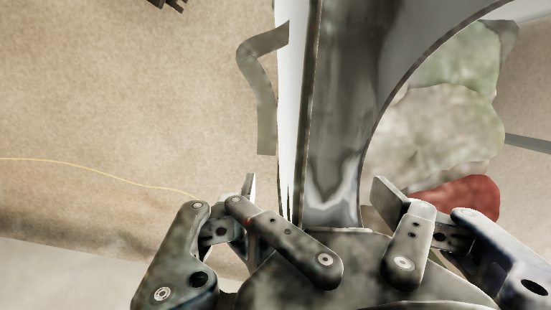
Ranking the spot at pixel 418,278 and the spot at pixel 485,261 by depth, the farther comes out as the spot at pixel 485,261.
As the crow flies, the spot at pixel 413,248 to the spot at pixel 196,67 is 66.2 cm.
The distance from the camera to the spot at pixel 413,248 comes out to 7.8 cm.
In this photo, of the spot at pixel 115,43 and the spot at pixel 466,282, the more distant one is the spot at pixel 115,43.
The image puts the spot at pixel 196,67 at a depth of 61.1 cm.
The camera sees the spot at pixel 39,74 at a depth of 61.4 cm.
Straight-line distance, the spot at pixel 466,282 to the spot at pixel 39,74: 95.3 cm.
